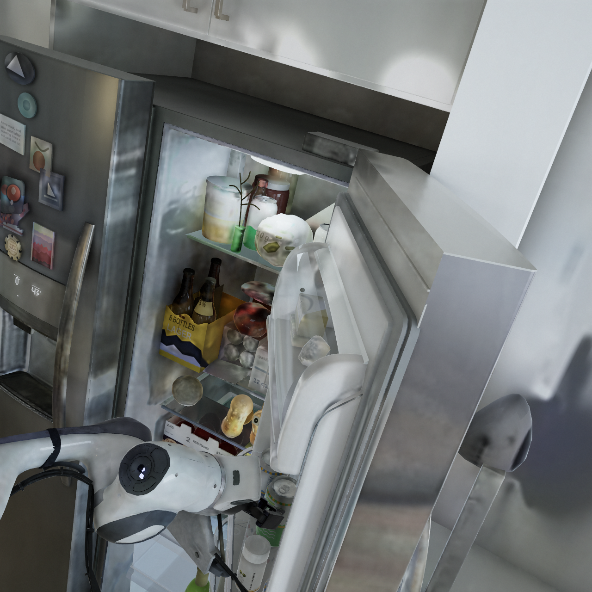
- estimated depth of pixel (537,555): 1.8 metres
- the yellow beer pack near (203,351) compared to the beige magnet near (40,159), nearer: The beige magnet
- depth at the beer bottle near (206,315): 1.4 metres
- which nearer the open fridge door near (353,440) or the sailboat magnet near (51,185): The open fridge door
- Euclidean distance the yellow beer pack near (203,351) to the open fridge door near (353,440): 0.8 metres
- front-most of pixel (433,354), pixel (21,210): Pixel (433,354)
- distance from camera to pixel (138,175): 1.3 metres
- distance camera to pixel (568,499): 1.7 metres
